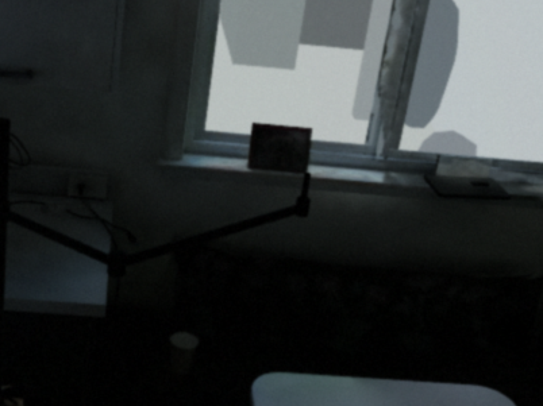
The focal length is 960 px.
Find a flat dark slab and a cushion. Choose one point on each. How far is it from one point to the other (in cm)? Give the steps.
Flat dark slab: pixel (488, 190), depth ≈ 312.7 cm
Cushion: pixel (347, 319), depth ≈ 308.7 cm
Difference in the image plane ≈ 62.1 cm
Depth difference = 312.7 − 308.7 = 4.0 cm
Distance = √(difference in the image plane² + depth difference²) = √(62.1² + 4.0²) = 62.2 cm
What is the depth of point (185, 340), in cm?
296.4
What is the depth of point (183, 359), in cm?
290.1
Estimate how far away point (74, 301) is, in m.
2.55
